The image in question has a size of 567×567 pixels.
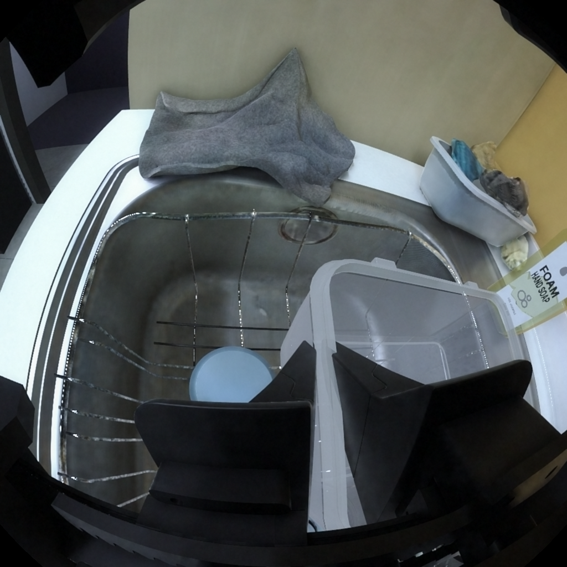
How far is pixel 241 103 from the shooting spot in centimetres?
25.6

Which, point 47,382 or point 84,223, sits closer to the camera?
point 47,382

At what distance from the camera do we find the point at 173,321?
32.4 centimetres

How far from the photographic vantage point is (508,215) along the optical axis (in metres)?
0.222

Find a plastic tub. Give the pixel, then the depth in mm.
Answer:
(441, 179), 257 mm

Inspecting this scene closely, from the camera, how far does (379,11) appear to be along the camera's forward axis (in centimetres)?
16.2

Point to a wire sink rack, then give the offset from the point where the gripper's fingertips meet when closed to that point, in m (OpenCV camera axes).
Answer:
(237,215), offset (-0.050, -0.083, 0.091)

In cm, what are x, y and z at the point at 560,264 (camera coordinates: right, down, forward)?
(26.3, -1.8, 14.0)

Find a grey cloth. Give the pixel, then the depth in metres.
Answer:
(292,130), 0.238 metres

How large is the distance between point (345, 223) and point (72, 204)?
249 millimetres

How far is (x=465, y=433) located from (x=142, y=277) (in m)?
0.289

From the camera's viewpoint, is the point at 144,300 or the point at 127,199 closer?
the point at 127,199

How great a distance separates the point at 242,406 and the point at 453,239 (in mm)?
344

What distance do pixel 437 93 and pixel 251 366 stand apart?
0.433 metres

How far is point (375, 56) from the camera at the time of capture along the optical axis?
0.720ft

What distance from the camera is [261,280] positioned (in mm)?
377

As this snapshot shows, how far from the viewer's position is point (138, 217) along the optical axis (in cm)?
17.7

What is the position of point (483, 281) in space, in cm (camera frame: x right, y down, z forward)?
(25.7, -0.2, 25.9)

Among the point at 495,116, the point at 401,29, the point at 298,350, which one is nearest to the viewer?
the point at 298,350

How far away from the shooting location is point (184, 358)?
307 millimetres
